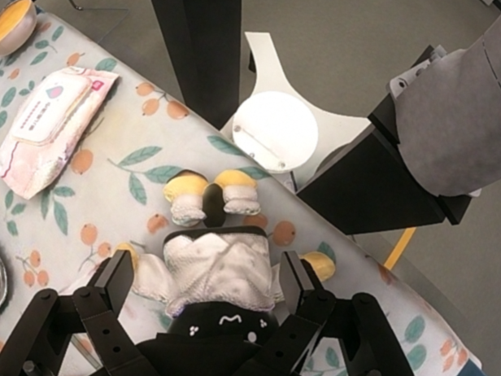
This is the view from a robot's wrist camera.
Report fingertip-to-spoon @ (97, 366) range.
About 193 millimetres straight-line.
Report fingertip-to-surface at (245, 192) range.
About 72 millimetres straight-line.
Report fingertip-to-surface at (455, 146) range.
About 236 millimetres straight-line.
